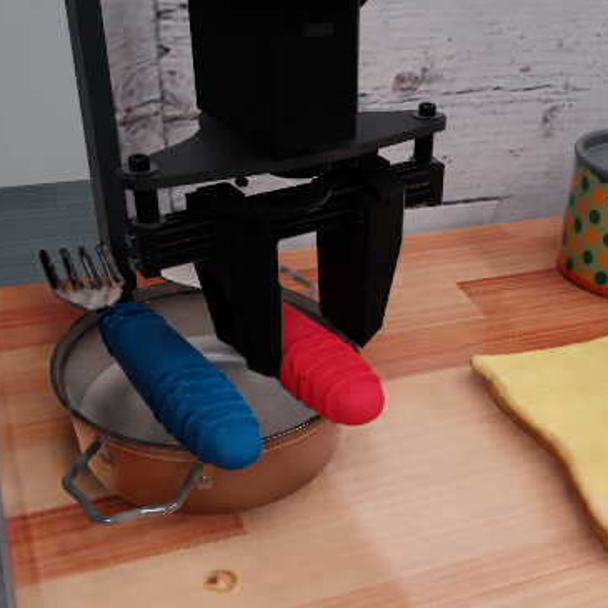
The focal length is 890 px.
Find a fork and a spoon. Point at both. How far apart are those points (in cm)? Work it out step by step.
Fork: pixel (167, 388), depth ≈ 25.3 cm
Spoon: pixel (317, 375), depth ≈ 26.2 cm
Difference across the image ≈ 4.2 cm
Depth difference = 26.2 - 25.3 = 0.9 cm
Total distance = √(difference across the image² + depth difference²) = √(4.2² + 0.9²) = 4.3 cm
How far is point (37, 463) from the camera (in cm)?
29.9
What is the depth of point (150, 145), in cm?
38.1
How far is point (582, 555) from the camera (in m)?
0.281
